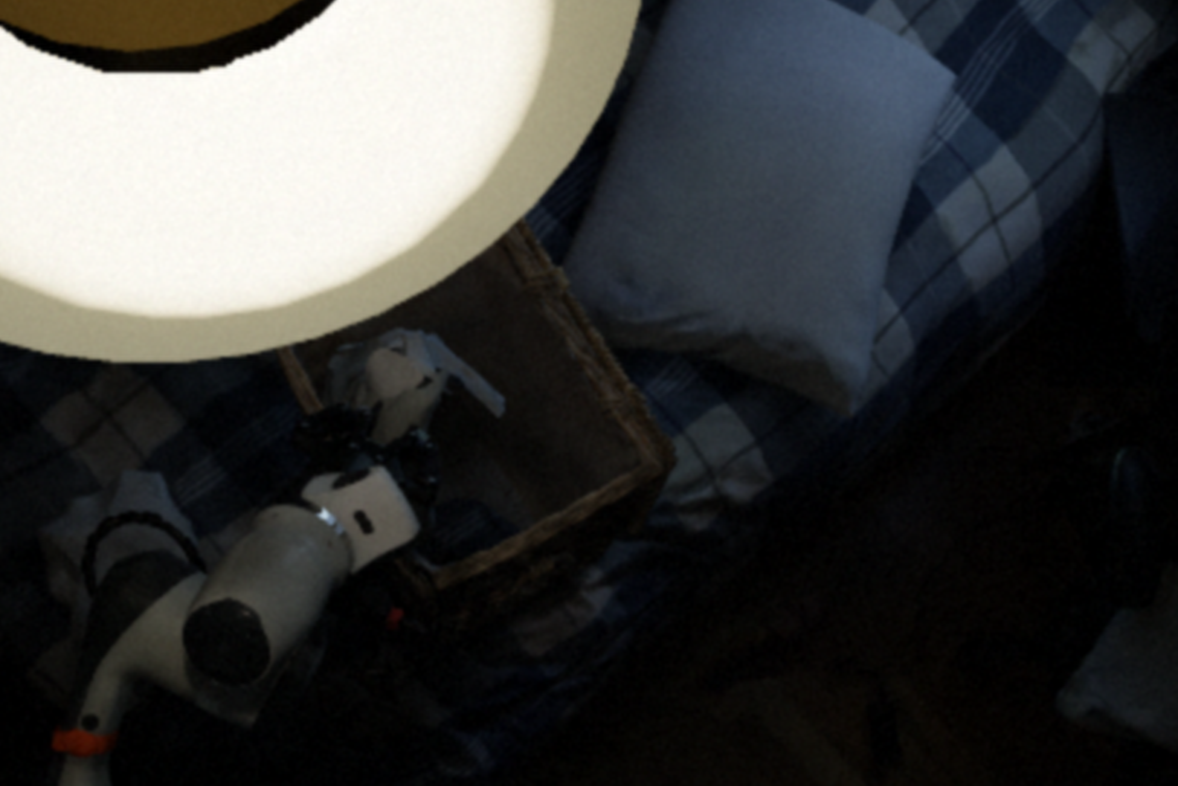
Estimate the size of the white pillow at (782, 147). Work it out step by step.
Actual size ~ 58.6 cm
Edge pixels: (700, 359), (838, 6)
Size in the image = sqrt((838 - 700)**2 + (359 - 6)**2) = 379 px
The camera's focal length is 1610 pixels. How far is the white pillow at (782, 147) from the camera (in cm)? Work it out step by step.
Depth = focal length * actual size / size in the image = 1610 * 58.6 / 379 = 248.9 cm
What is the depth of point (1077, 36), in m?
2.592
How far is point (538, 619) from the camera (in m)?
2.289
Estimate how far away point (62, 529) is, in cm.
217.6
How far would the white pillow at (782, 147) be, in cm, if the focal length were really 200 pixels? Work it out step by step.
Depth = focal length * actual size / size in the image = 200 * 58.6 / 379 = 30.9 cm
